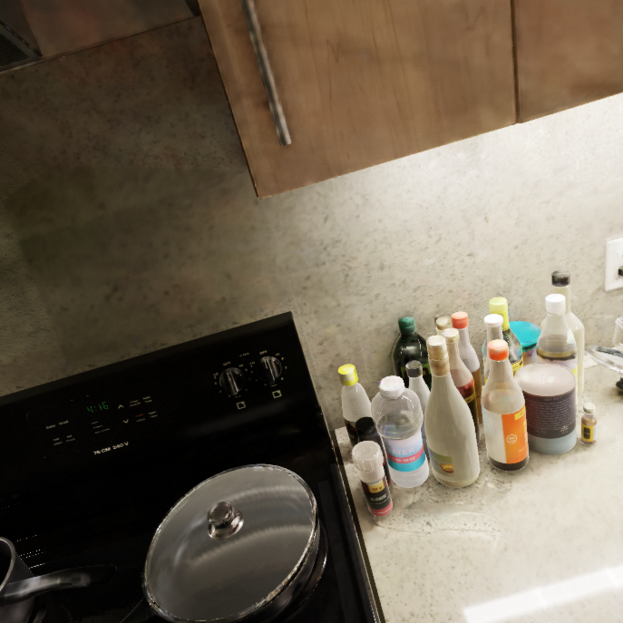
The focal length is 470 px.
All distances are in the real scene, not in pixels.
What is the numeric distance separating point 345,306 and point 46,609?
0.723 meters

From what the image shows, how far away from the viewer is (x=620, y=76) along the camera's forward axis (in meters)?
0.525

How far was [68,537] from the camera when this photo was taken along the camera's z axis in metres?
0.866

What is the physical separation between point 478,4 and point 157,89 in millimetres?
478

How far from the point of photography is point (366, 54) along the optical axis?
1.593 ft

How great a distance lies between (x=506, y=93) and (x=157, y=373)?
0.656 meters

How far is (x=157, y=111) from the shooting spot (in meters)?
0.742

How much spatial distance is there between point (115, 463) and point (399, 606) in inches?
21.07

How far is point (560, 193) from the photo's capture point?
0.886m

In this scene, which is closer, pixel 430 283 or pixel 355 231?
pixel 355 231

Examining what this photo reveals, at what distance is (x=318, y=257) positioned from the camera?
874mm

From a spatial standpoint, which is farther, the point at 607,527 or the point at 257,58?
the point at 607,527

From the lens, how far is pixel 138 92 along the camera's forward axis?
72.7 cm

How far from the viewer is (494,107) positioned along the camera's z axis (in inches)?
20.57

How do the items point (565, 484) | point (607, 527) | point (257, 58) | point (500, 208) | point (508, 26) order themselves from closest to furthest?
point (257, 58) → point (508, 26) → point (607, 527) → point (565, 484) → point (500, 208)

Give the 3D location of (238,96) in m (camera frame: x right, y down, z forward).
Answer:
(-0.076, -0.221, 0.488)

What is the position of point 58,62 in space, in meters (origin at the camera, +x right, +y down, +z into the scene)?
(-0.373, -0.367, 0.698)
